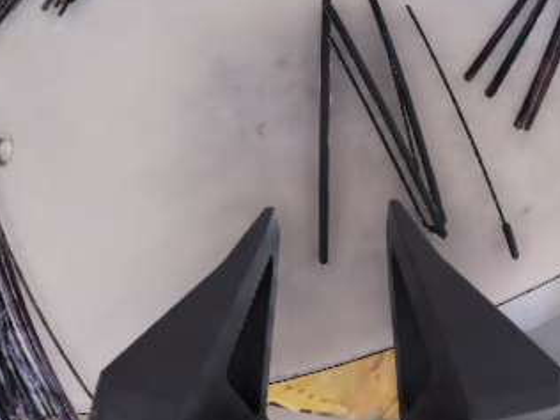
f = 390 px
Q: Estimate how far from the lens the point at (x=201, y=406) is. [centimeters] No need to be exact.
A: Roughly 6 cm from the viewpoint.
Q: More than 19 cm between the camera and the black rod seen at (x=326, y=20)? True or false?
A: false
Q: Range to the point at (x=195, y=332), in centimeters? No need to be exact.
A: Depth: 7 cm.
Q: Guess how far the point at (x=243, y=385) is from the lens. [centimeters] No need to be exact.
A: The point at (x=243, y=385) sits about 10 cm away.
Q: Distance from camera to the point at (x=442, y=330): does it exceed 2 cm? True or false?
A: true
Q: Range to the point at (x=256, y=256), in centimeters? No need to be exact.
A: 10 cm from the camera.
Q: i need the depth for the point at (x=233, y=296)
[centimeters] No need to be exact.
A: Approximately 8 cm.
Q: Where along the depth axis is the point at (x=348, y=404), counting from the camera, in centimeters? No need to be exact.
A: Close to 22 cm.
